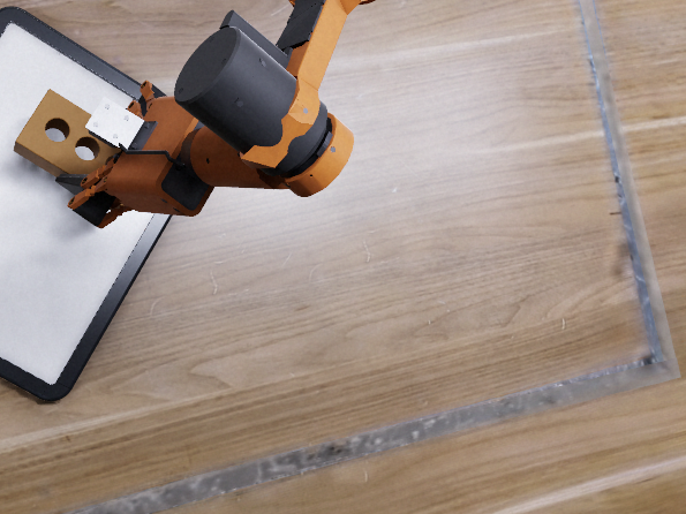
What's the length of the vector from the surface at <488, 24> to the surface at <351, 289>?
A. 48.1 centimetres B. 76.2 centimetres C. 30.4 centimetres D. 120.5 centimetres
C
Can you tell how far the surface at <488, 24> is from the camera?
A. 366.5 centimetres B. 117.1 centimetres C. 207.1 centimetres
B
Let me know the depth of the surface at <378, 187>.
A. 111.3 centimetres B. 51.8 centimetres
A
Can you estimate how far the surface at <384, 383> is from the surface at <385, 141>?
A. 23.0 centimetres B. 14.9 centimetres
A
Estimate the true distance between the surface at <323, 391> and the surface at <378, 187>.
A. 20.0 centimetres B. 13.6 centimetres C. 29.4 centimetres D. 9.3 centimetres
A
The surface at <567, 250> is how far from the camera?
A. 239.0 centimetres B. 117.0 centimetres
B
